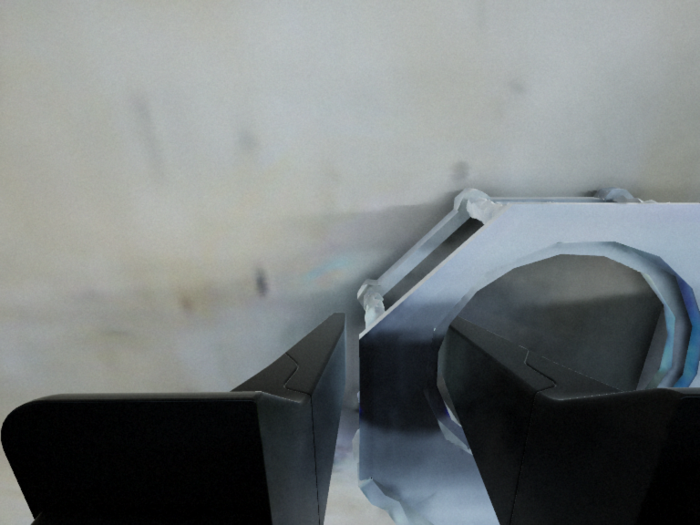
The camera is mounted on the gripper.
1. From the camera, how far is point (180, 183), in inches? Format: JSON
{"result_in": 4.3}
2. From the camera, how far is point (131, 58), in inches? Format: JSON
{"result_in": 3.8}
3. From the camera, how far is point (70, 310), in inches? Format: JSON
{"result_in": 4.8}
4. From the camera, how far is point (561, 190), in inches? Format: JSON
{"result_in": 4.3}
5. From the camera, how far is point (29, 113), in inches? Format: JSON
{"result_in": 4.0}
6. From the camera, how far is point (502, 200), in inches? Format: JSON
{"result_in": 4.1}
